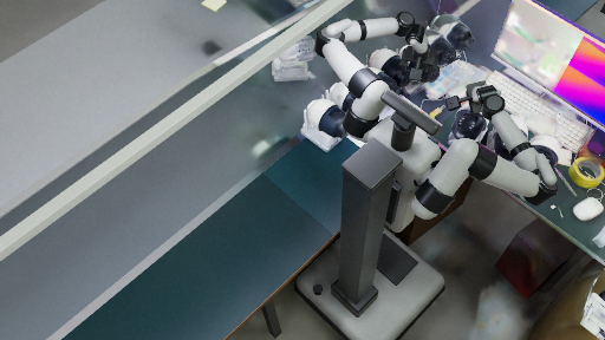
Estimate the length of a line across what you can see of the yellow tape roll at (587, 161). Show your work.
Real span: about 11.4 cm
Opposite edges: (577, 184), (596, 160)
Apparent span = sqrt((596 - 577)^2 + (184 - 160)^2) = 31 px
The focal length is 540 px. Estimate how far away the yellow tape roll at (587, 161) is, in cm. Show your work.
Distance = focal length * real span / apparent span = 540 * 11.4 / 31 = 198.6 cm
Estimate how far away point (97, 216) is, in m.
1.962
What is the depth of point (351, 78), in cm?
152.4
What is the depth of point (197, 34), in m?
2.425
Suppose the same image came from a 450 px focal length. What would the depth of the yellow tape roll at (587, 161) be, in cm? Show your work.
Distance = focal length * real span / apparent span = 450 * 11.4 / 31 = 165.5 cm
